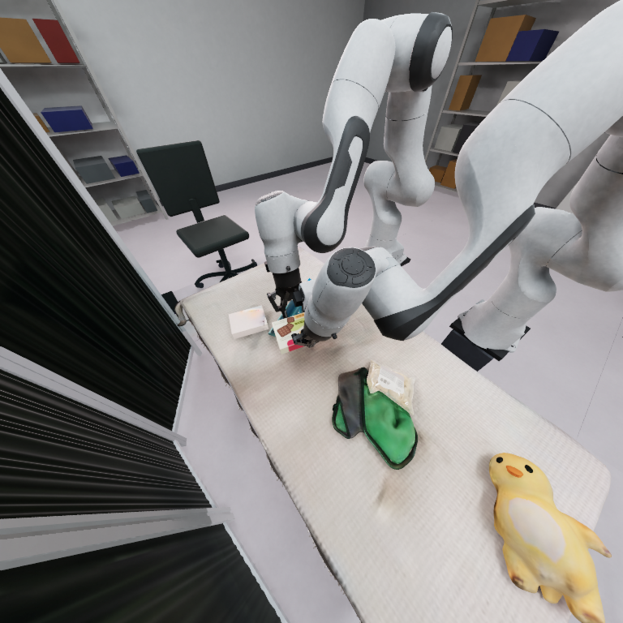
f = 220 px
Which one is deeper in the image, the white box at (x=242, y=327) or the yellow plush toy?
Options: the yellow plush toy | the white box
the white box
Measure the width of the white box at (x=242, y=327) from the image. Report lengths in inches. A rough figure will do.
5 inches
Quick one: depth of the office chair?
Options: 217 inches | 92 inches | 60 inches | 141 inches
60 inches
